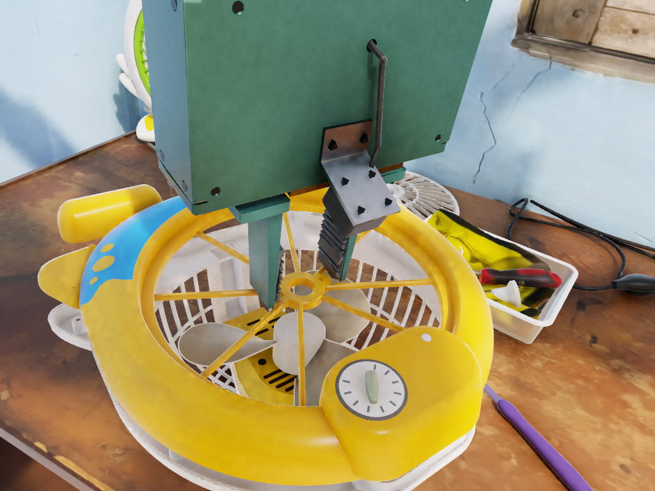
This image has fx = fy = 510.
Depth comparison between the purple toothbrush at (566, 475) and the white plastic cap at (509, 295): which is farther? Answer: white plastic cap
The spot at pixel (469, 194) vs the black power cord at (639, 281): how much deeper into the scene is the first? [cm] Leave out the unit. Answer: 18.3
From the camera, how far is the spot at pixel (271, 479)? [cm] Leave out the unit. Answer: 23.0
